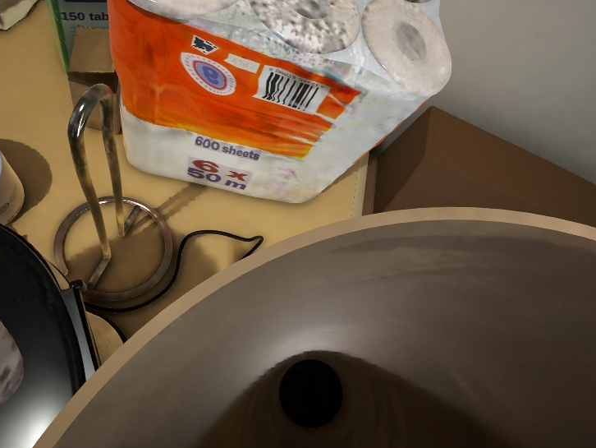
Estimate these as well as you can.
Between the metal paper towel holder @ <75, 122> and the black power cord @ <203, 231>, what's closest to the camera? Weighing the metal paper towel holder @ <75, 122> against the black power cord @ <203, 231> for camera distance, the nearer is the metal paper towel holder.
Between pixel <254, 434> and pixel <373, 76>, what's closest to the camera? Weighing pixel <254, 434> against pixel <373, 76> for camera distance, the nearer is pixel <254, 434>.
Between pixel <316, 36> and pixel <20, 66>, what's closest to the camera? Weighing pixel <316, 36> against pixel <20, 66> for camera distance, the nearer is pixel <316, 36>.
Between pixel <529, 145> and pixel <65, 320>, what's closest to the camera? Weighing pixel <529, 145> against pixel <65, 320> for camera distance, the nearer is pixel <65, 320>.
